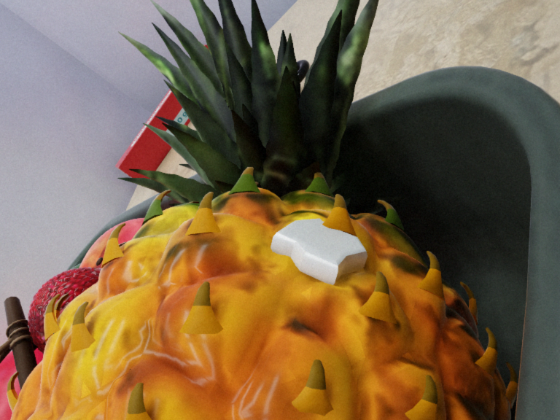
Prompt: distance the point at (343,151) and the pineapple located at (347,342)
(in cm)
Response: around 9.3 centimetres

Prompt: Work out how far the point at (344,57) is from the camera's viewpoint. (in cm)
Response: around 14.3 centimetres

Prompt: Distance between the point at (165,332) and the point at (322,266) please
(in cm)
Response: around 2.7 centimetres

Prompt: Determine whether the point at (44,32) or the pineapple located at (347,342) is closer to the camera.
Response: the pineapple located at (347,342)

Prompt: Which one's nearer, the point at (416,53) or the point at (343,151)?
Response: the point at (343,151)

